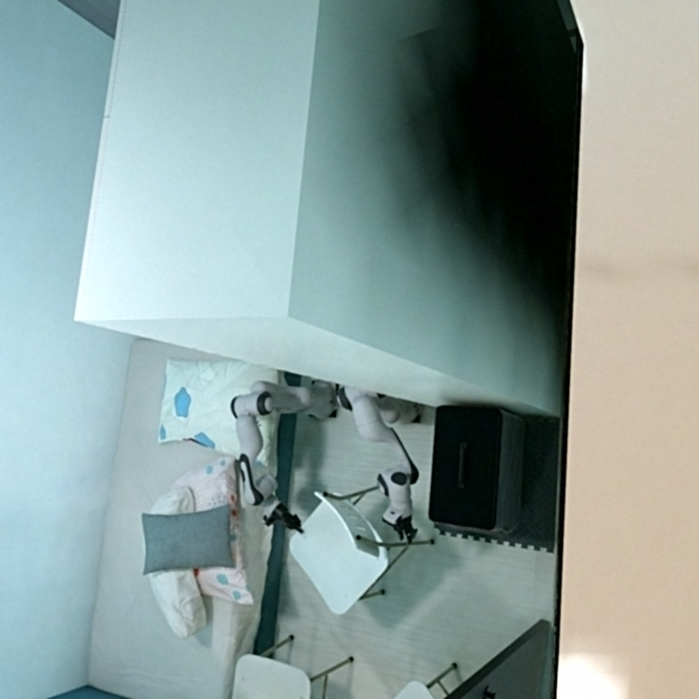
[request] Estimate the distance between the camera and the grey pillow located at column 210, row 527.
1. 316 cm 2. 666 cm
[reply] 1
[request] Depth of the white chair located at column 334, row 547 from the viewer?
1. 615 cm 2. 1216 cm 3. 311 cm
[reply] 3
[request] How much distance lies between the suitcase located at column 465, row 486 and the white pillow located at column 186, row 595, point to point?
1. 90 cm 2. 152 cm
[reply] 2
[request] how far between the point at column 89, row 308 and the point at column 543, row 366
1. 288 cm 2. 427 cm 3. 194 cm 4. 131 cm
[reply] 3
